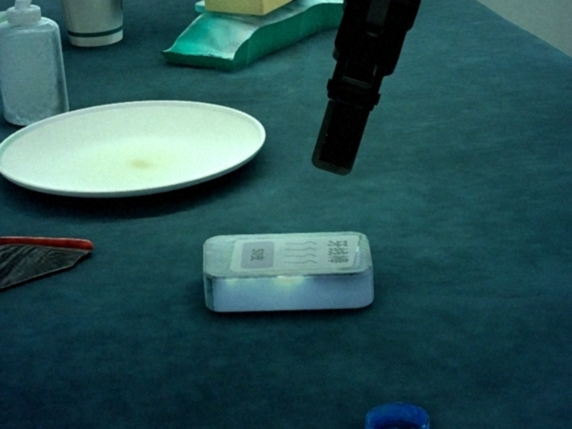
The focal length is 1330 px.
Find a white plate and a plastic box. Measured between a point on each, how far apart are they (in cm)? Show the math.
White plate: pixel (194, 130), depth ≈ 104.4 cm
Plastic box: pixel (212, 304), depth ≈ 76.0 cm
Gap across the image ≈ 12.1 cm
Depth gap = 104.4 − 76.0 = 28.4 cm
Total distance = √(gap across the image² + depth gap²) = √(12.1² + 28.4²) = 30.9 cm
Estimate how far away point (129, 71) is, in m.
1.234
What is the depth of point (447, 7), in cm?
139.3
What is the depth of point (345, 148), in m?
0.687
